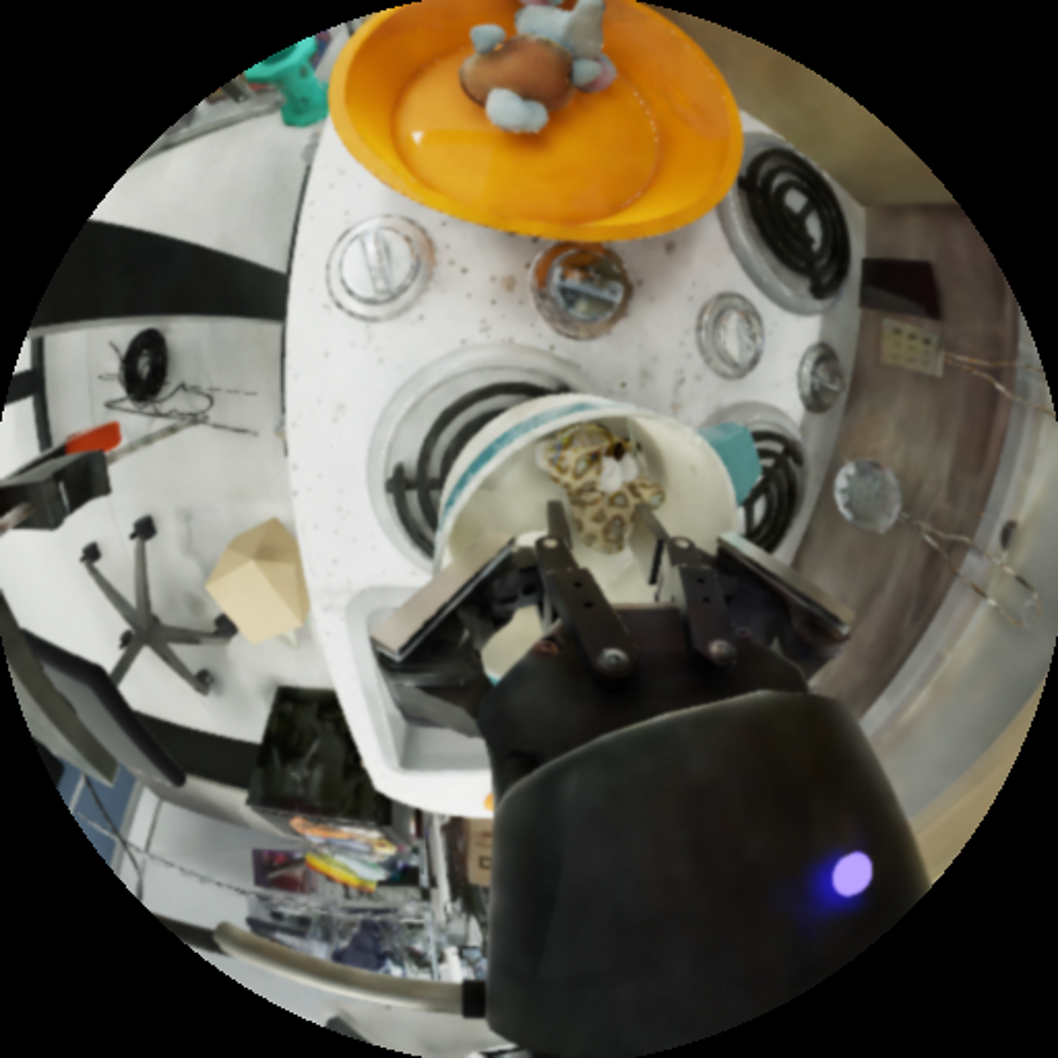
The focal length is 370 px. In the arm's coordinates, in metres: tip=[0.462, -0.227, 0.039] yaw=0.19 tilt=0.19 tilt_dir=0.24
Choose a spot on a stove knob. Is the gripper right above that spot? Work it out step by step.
Stove knob: pixel (391, 259)
Where the gripper would land: (586, 507)
Error right in the picture: about -0.086 m
Error up in the picture: about 0.119 m
Picture right, in the arm's axes = (cos(yaw), sin(yaw)) = (cos(0.19), sin(0.19)) = (0.982, 0.189)
Picture up, in the arm's axes = (-sin(yaw), cos(yaw)) = (-0.189, 0.982)
Move = error right * picture right + error up * picture up = -0.086 * (0.982, 0.189) + 0.119 * (-0.189, 0.982) = (-0.107, 0.101) m
Goal = tip + move = (0.462, -0.227) + (-0.107, 0.101) = (0.355, -0.126) m
Distance to move = sqrt((-0.107)^2 + 0.101^2) = 0.147 m
Lined up (within 0.02 m)? 0.147 >= 0.02, so no
